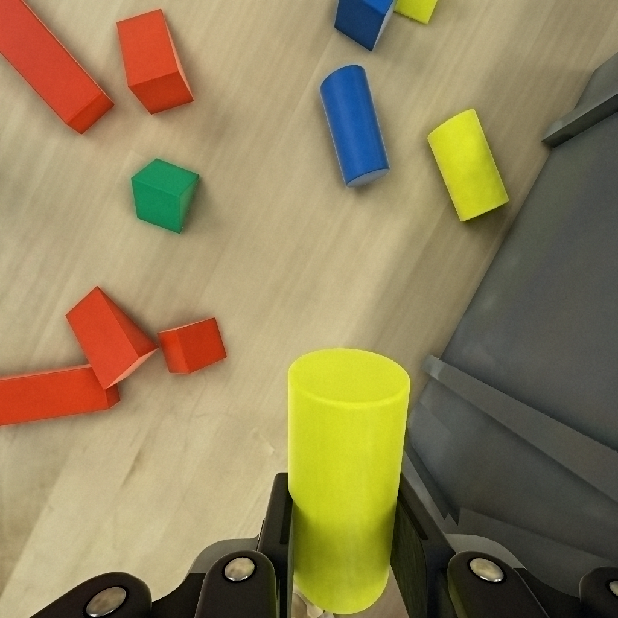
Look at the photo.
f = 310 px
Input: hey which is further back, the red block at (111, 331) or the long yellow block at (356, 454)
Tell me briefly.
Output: The red block, by depth.
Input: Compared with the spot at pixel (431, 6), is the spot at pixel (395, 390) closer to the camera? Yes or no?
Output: yes
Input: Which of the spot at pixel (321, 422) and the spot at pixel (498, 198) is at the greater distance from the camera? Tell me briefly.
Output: That would be the spot at pixel (498, 198).
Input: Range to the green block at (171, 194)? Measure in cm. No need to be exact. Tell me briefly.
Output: It's about 18 cm away.
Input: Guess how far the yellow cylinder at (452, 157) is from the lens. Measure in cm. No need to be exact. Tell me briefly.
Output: Maybe 19 cm.
